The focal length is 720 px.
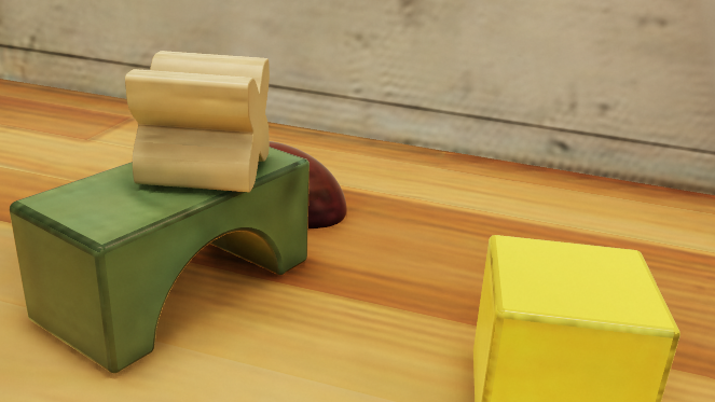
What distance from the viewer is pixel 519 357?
0.399 feet

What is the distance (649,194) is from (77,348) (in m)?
0.182

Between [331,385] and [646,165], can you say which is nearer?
[331,385]

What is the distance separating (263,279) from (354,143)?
100 millimetres

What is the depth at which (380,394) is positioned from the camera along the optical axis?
0.142m

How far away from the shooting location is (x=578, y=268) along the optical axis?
0.133 metres

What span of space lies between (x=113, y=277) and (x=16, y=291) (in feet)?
0.157

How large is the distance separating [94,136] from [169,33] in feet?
0.170

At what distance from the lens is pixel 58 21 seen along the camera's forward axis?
0.295 meters

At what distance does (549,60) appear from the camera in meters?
0.241

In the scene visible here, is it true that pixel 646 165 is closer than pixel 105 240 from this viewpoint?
No

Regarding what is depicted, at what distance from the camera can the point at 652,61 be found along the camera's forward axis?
23.1 centimetres

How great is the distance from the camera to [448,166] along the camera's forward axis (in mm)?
252

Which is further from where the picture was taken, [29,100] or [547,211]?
[29,100]

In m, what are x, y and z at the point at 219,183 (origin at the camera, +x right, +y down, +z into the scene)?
(-0.029, -0.004, 0.152)

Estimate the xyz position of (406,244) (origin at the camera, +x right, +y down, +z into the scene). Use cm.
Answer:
(1.3, 1.2, 19.9)

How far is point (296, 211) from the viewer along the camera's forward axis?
0.176 metres
